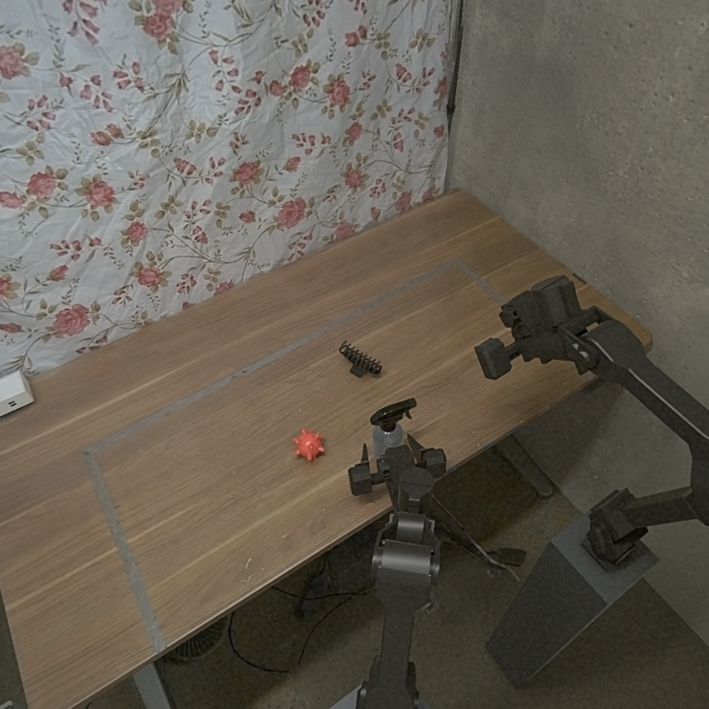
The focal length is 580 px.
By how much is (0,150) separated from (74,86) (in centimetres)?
17.8

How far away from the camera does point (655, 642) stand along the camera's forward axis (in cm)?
176.8

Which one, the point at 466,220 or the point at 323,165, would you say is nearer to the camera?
the point at 323,165

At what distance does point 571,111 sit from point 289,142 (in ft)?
2.176

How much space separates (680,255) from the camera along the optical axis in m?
1.257

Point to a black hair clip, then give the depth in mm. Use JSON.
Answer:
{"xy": [358, 367], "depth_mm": 1347}

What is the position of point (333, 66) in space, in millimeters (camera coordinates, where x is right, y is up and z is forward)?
(-47, 657, 1321)

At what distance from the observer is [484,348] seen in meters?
0.946

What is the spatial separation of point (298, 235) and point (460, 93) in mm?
614

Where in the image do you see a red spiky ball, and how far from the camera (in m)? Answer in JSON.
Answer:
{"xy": [310, 448], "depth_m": 1.175}

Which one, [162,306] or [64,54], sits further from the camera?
[162,306]

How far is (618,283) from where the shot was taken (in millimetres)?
1440

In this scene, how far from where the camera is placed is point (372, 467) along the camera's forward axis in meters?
1.204

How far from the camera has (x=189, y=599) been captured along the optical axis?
105.0 centimetres

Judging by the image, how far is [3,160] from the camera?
1069mm

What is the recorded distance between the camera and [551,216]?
1.537 m

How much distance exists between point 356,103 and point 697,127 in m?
0.743

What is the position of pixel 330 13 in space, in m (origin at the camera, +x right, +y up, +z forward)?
(-0.052, 0.729, 1.236)
